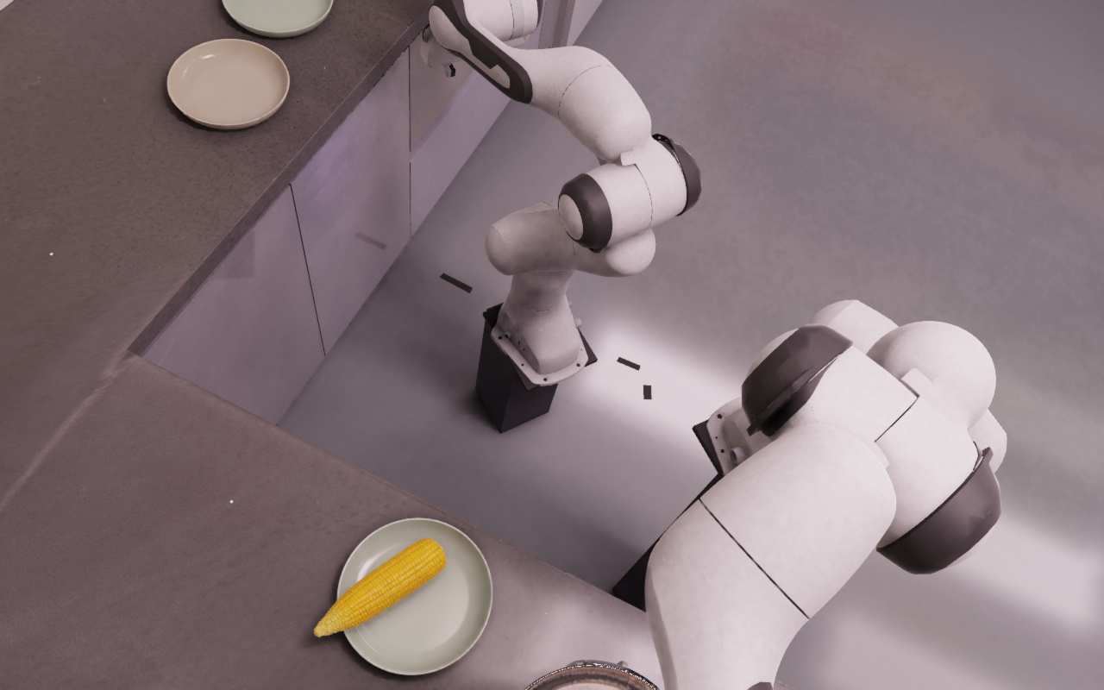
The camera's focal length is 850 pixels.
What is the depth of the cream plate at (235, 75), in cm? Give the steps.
Real size ≈ 19.8 cm
Edge pixels: (167, 84), (289, 84)
Size in the image = 289 - 167 = 122 px
Distance from the camera = focal length × real size / size in the image = 850 × 19.8 / 122 = 138.0 cm
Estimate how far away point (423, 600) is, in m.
1.117
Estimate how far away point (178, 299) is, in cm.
129.6
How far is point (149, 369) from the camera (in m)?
1.217
